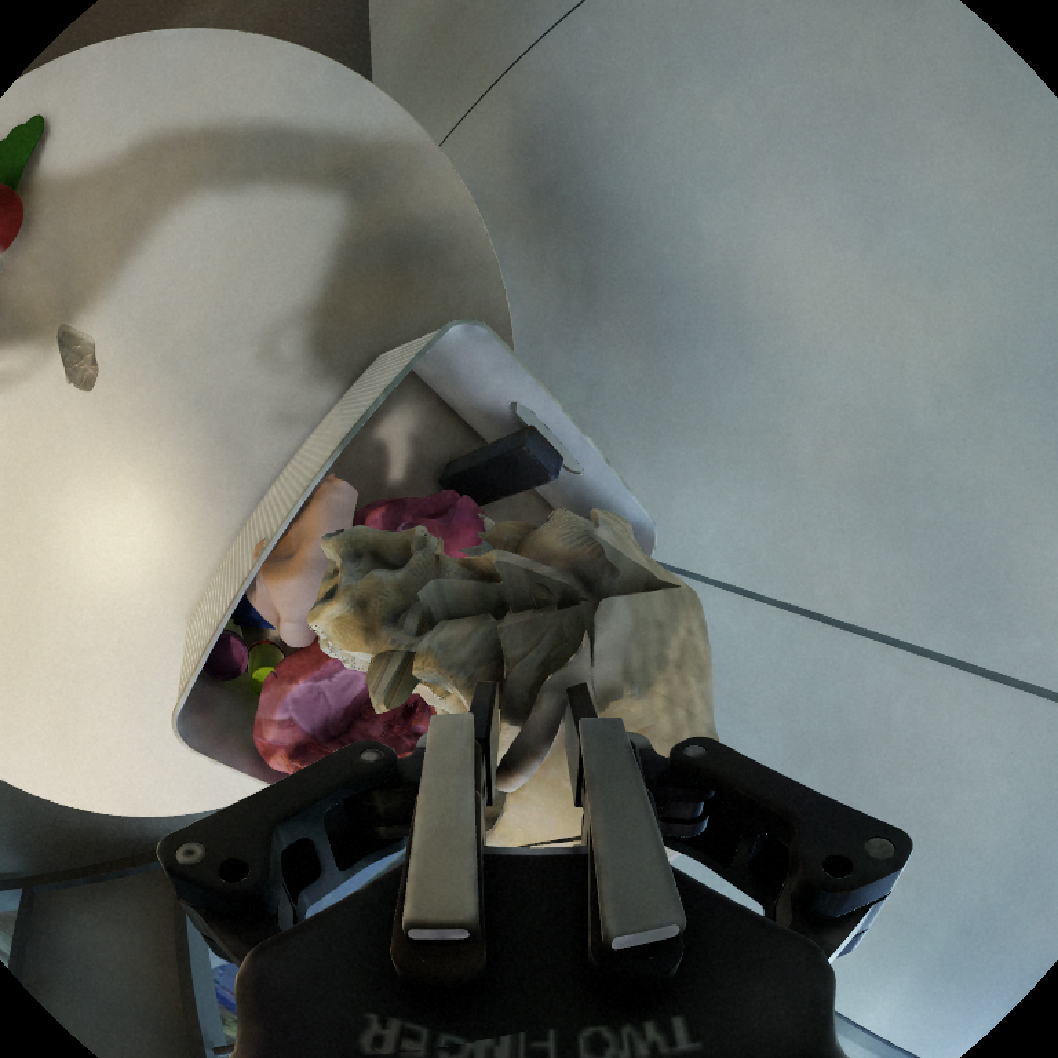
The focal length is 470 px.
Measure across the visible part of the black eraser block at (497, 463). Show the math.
True size: about 5.5 cm
Edges: (489, 443), (511, 495)
Size in pixels = sqrt((511 - 489)^2 + (495 - 443)^2) = 56 px
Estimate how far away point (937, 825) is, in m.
0.36
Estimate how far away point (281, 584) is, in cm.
26.0
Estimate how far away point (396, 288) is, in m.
0.42
